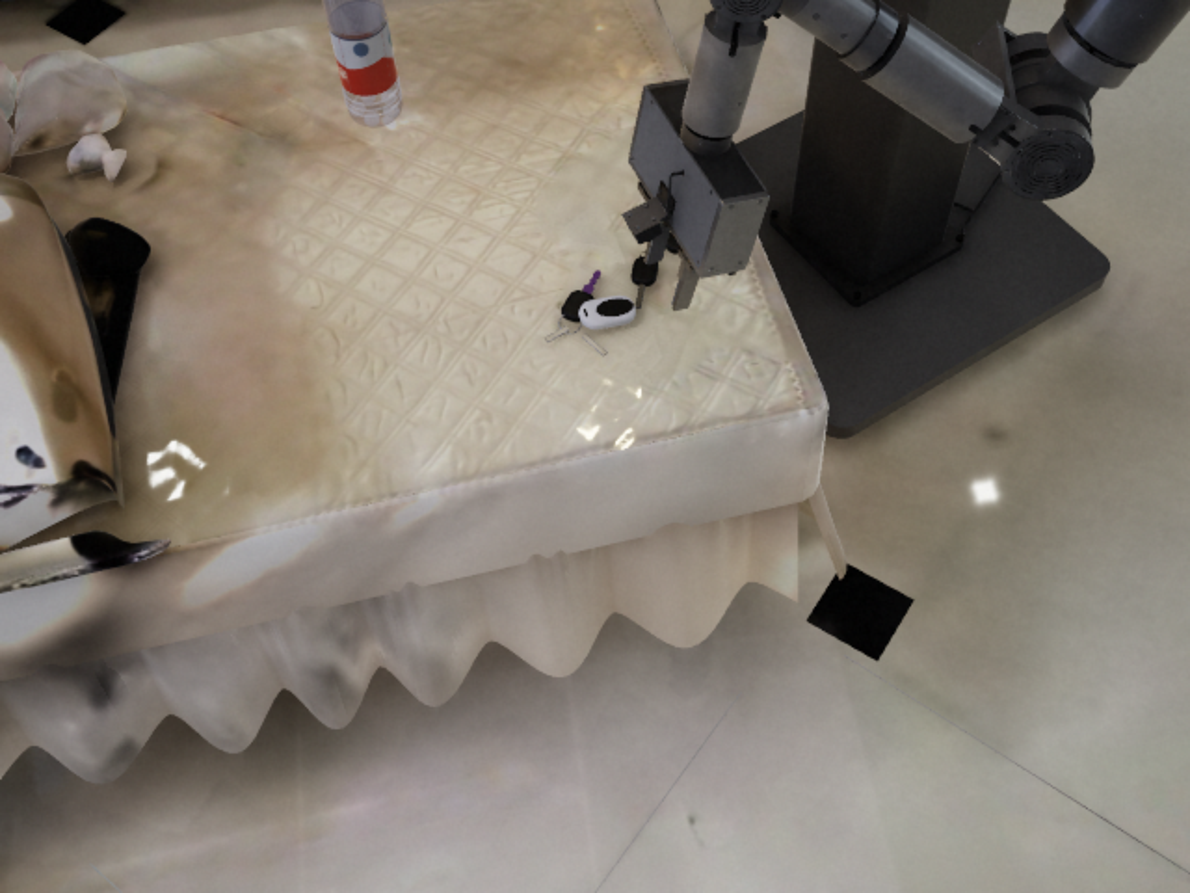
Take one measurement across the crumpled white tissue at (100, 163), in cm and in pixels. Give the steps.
Physical size: about 5.6 cm
Opposite edges: (74, 146), (117, 174)
Apparent size = sqrt((117 - 74)^2 + (174 - 146)^2) = 51 px
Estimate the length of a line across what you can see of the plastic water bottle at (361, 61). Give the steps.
Physical size: about 6.1 cm
Opposite edges: (336, 66), (393, 55)
Apparent size = sqrt((393 - 336)^2 + (66 - 55)^2) = 58 px
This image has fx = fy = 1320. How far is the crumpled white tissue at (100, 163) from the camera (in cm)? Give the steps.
Distance = focal length * physical size / apparent size = 1320 * 5.6 / 51 = 144.9 cm
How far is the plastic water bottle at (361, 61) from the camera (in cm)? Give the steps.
Distance = focal length * physical size / apparent size = 1320 * 6.1 / 58 = 138.8 cm
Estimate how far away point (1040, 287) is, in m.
1.767
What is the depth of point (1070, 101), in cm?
109.5
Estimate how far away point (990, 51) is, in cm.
114.8
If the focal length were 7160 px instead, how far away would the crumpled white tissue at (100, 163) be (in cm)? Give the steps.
Distance = focal length * physical size / apparent size = 7160 * 5.6 / 51 = 786.2 cm
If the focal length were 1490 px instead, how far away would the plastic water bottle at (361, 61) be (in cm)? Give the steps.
Distance = focal length * physical size / apparent size = 1490 * 6.1 / 58 = 156.7 cm
